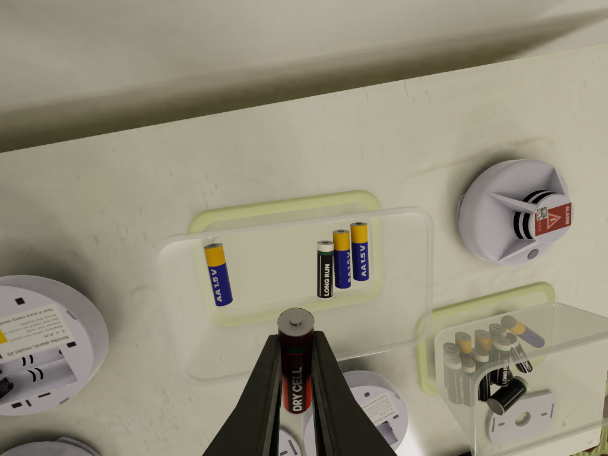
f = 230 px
- distance from camera to the yellow blue batteries at [341, 262]: 19.2cm
- less depth (point [593, 217] vs point [369, 164]): Point [369, 164]
- the blue battery at [219, 288] z distance from camera: 18.2cm
- point [67, 209] observed depth: 17.2cm
- measured distance the yellow blue batteries at [341, 262] to the blue battery at [219, 288]: 10.0cm
- camera range to point [477, 2]: 15.8cm
- more remote of point [85, 75] and point [45, 452]: Point [45, 452]
- point [386, 356] depth: 24.1cm
